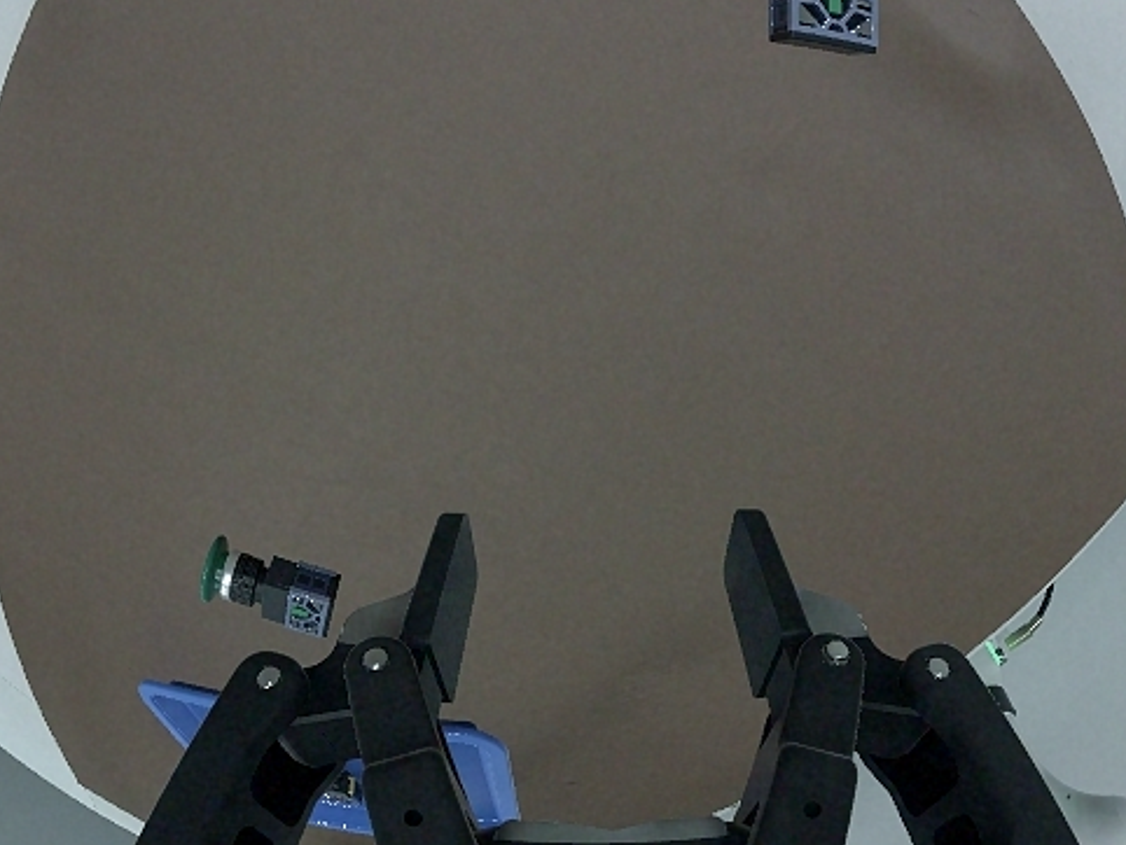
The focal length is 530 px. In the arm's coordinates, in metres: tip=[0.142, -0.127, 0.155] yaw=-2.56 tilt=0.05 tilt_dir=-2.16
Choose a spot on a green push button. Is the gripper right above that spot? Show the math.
Green push button: pixel (302, 596)
Where the gripper would land: (582, 365)
Gap right in the picture ≈ -0.151 m
Gap up in the picture ≈ -0.110 m
Picture right, in the arm's axes = (cos(yaw), sin(yaw)) = (cos(-2.56), sin(-2.56)) = (-0.836, -0.549)
Picture up, in the arm's axes = (-sin(yaw), cos(yaw)) = (0.549, -0.836)
Move = gap right × picture right + gap up × picture up = -0.151 × (-0.836, -0.549) + (-0.110) × (0.549, -0.836) = (0.066, 0.175) m
Target = tip + move = (0.142, -0.127) + (0.066, 0.175) = (0.208, 0.048) m
Distance to move = √(0.066² + 0.175²) = 0.187 m
Lined up (within 0.02 m)? 0.187 ≥ 0.02, so no
